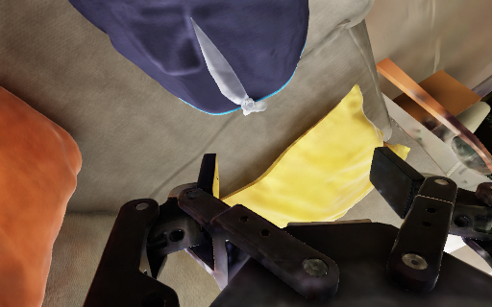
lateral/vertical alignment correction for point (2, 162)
For the TCP to aim directly at point (2, 162), the required in-plane correction is 206 millimetres left and 24 millimetres down.

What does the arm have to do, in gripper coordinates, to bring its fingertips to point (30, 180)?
The hand-frame displacement from the fingertips to point (30, 180) is 199 millimetres left, 46 millimetres down and 59 millimetres forward.

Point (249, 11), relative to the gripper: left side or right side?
For alignment with point (249, 11), the direction of travel is left.

